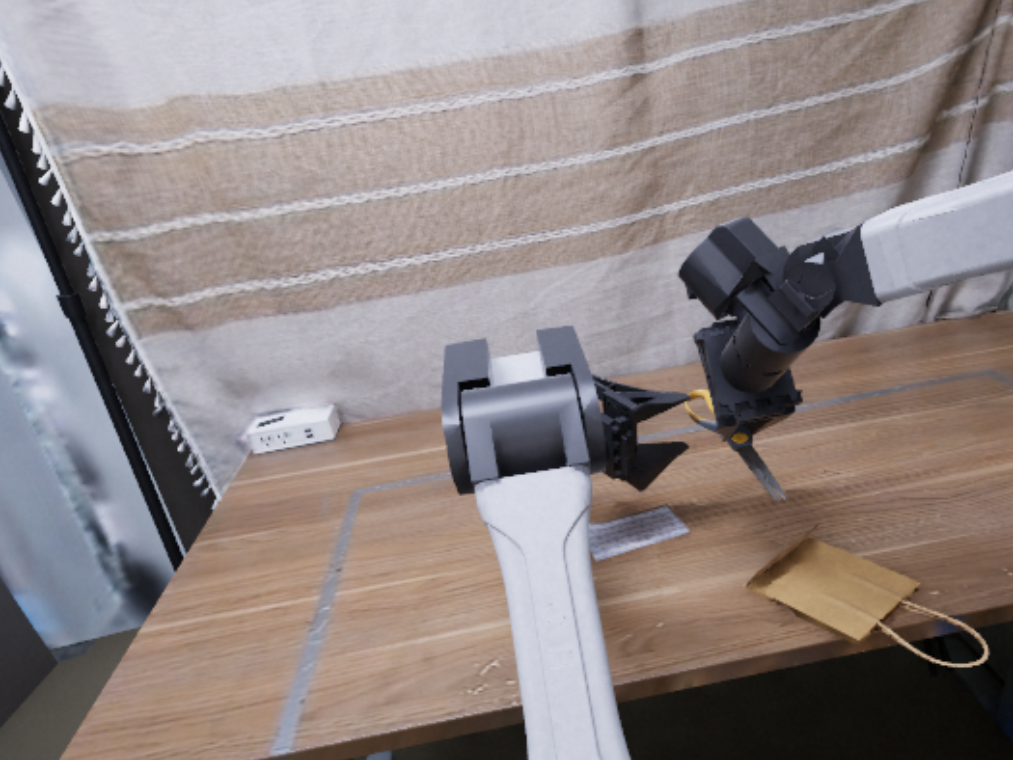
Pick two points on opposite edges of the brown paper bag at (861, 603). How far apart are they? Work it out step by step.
Real size ≈ 20.7 cm
Edge pixels: (779, 554), (969, 667)
Apparent size = √((969 - 779)² + (667 - 554)²) = 221 px
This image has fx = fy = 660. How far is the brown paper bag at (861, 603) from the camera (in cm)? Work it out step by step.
Depth = focal length × real size / apparent size = 660 × 20.7 / 221 = 61.8 cm
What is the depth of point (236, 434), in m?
1.197
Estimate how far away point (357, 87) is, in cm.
98.1
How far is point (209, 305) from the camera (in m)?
1.077
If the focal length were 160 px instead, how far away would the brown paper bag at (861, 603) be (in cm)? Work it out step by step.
Depth = focal length × real size / apparent size = 160 × 20.7 / 221 = 15.0 cm
